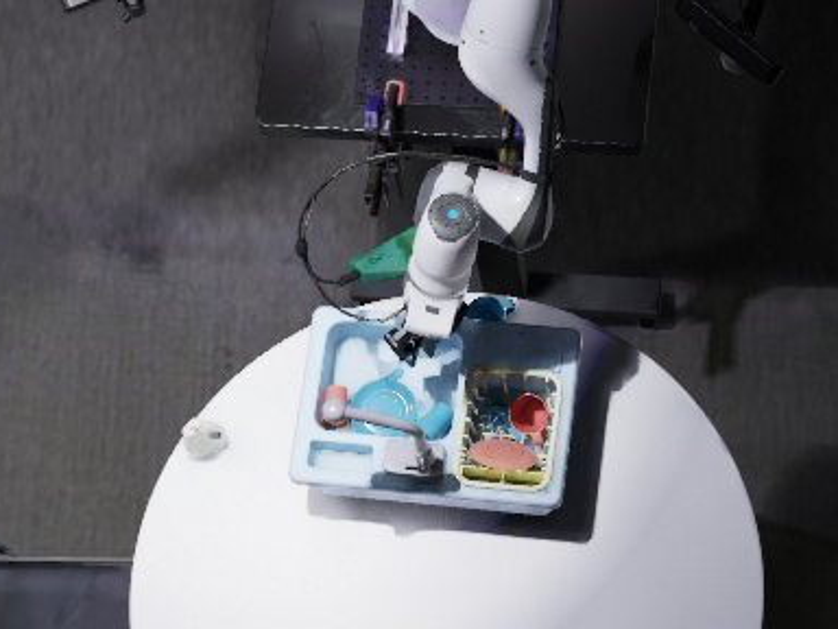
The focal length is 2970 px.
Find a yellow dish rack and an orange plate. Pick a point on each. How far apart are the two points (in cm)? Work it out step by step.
Yellow dish rack: pixel (527, 485), depth ≈ 417.2 cm
Orange plate: pixel (485, 451), depth ≈ 420.7 cm
Offset across the image ≈ 7.5 cm
Depth offset = 420.7 - 417.2 = 3.5 cm
Total distance = √(offset across the image² + depth offset²) = √(7.5² + 3.5²) = 8.3 cm
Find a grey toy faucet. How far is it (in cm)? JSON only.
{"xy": [417, 459], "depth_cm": 415.9}
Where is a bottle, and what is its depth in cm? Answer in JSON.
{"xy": [214, 437], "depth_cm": 431.6}
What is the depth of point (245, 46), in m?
5.785
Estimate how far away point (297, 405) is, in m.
4.365
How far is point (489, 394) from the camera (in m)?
4.281
